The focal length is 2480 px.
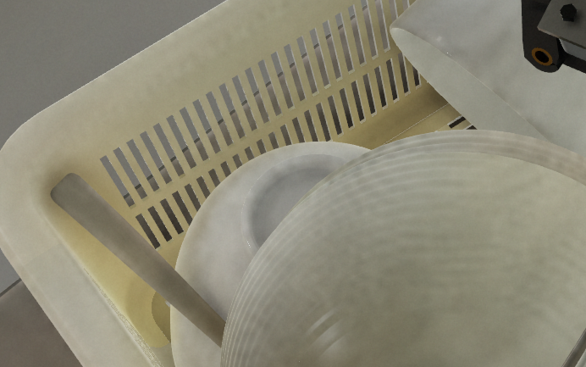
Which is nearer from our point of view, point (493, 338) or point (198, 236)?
point (493, 338)

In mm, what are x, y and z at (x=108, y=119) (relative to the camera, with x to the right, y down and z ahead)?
(-68, -23, 917)

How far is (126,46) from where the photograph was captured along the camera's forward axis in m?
1.981

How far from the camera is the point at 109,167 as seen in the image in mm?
1927

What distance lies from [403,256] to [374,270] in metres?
0.010

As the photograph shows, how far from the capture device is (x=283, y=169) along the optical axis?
909 mm

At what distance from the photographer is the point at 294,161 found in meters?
0.909

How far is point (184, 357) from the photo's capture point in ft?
3.092

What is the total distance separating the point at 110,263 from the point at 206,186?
69 millimetres

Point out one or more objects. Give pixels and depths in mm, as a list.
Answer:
- long utensil [99,211]: 907 mm
- cream draining basket [181,74]: 924 mm

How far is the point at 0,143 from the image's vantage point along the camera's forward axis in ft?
6.379

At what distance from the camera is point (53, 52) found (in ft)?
6.506

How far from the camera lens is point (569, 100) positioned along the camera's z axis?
2.972 ft

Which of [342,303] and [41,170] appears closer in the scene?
[342,303]

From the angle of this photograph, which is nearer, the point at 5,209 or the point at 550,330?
the point at 550,330

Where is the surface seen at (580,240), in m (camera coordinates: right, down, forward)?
(0.093, 0.018, 0.802)

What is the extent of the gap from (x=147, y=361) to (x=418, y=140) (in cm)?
12.2

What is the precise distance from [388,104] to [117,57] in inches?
38.75
